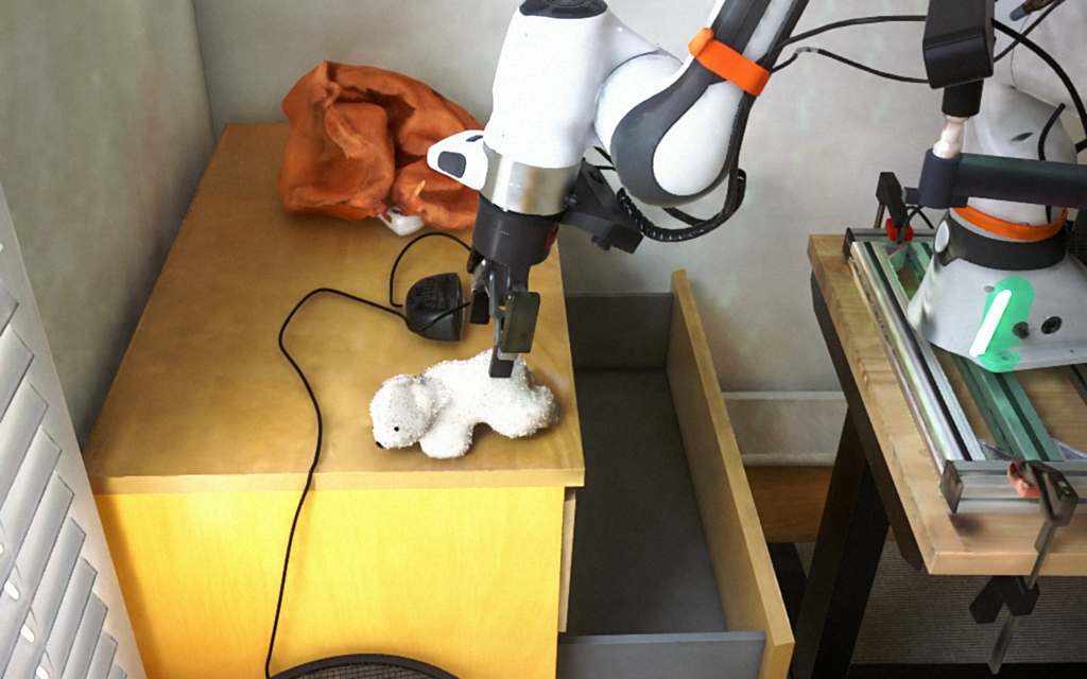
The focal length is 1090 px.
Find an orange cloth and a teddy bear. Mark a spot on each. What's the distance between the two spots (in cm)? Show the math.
Orange cloth: pixel (377, 127), depth ≈ 140.8 cm
Teddy bear: pixel (398, 403), depth ≈ 103.7 cm
Difference in the image plane ≈ 34.2 cm
Depth difference = 140.8 - 103.7 = 37.1 cm
Straight-line distance = √(difference in the image plane² + depth difference²) = √(34.2² + 37.1²) = 50.5 cm
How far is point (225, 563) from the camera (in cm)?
111.9
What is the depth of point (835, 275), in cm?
143.7
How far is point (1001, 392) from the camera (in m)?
1.180
